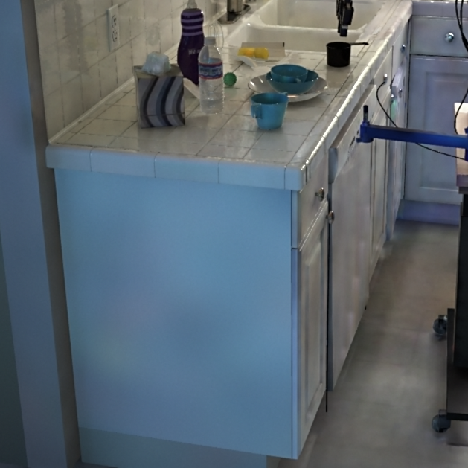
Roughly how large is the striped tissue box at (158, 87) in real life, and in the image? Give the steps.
Actual size ≈ 18.8 cm
Endpoints: (157, 51), (161, 127)
Size in the image = √((161 − 157)² + (127 − 51)²) = 76 px
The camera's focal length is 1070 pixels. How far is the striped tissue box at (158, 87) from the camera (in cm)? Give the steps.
Distance from the camera = focal length × actual size / size in the image = 1070 × 18.8 / 76 = 264.7 cm
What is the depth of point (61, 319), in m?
2.72
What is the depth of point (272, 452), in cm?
273.4
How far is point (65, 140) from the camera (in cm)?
258.5
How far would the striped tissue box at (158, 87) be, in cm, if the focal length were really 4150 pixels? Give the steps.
Distance from the camera = focal length × actual size / size in the image = 4150 × 18.8 / 76 = 1026.6 cm
